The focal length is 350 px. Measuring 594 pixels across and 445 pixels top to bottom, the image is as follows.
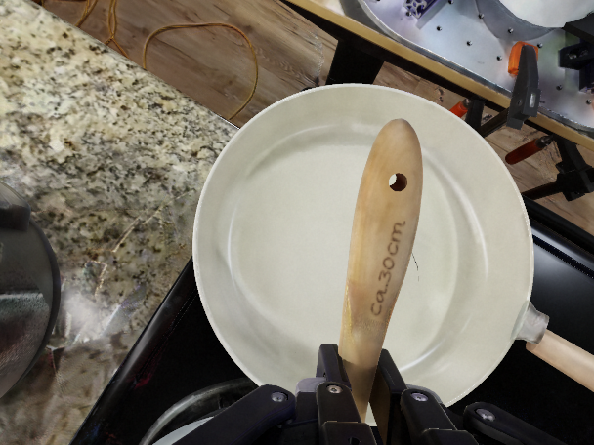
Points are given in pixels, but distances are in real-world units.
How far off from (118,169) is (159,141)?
5.6cm

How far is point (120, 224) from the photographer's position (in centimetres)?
40.0

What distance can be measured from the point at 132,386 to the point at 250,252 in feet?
0.53

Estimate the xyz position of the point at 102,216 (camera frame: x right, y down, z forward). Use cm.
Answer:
(-21.9, -0.7, 39.9)

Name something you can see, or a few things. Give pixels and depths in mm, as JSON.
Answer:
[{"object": "wooden spatula", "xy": [379, 226], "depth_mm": 123}]

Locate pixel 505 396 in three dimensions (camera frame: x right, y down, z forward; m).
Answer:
(0.207, 0.173, 0.349)

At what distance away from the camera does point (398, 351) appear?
336 millimetres

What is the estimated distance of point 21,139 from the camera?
0.40m

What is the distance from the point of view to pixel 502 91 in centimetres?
41.8

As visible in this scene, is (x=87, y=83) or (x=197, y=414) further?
(x=87, y=83)

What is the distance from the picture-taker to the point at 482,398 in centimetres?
34.7

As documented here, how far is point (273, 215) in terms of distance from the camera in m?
0.35

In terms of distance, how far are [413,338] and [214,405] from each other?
20.5 cm

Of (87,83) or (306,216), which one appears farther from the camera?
(87,83)

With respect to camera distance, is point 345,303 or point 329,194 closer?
point 345,303

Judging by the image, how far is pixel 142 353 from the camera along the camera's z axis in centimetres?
32.4

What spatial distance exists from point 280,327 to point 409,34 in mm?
360

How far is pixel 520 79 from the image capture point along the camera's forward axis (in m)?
0.40
